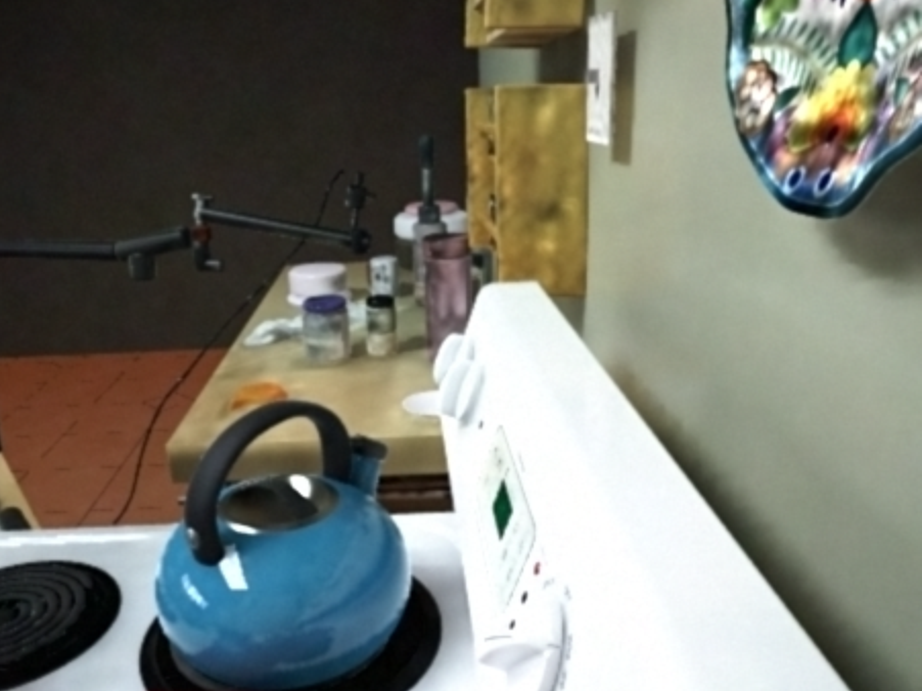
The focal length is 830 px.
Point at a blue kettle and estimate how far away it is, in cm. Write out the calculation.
Pixel: (234, 616)
Opposite edges: (242, 686), (343, 425)
Apparent span = sqrt((343 - 242)^2 + (686 - 425)^2) = 280 px
True span ≈ 21.0 cm
Depth = focal length * true span / apparent span = 830 * 21.0 / 280 = 62.2 cm
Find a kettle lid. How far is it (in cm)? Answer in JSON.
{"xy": [289, 501], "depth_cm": 63.1}
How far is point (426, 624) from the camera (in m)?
0.684
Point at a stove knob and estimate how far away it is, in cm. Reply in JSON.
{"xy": [524, 669], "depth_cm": 35.5}
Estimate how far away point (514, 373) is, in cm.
57.3
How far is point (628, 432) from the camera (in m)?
0.444
